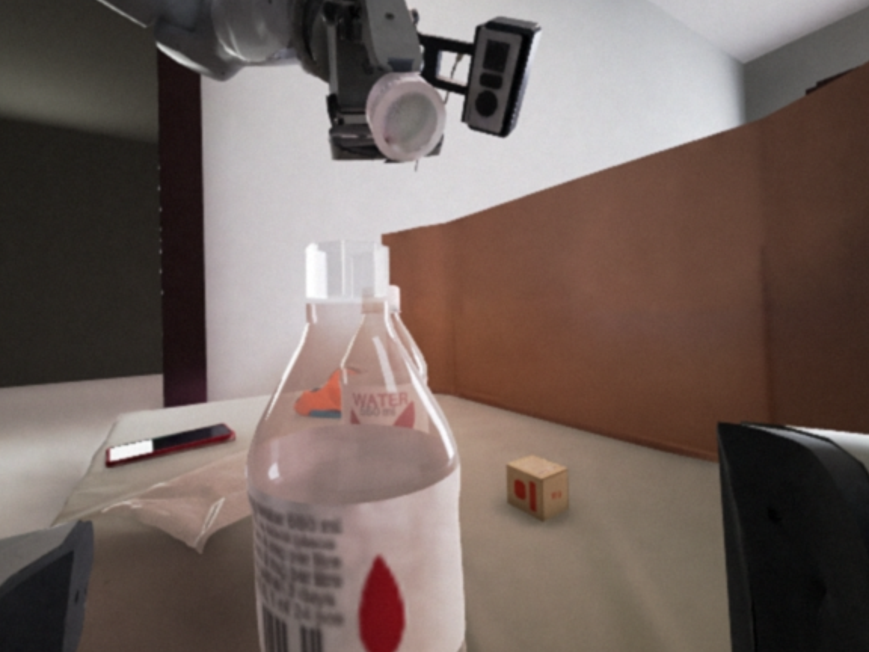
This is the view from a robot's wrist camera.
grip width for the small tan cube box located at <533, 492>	6.1 centimetres
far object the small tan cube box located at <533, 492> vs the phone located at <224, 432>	The phone
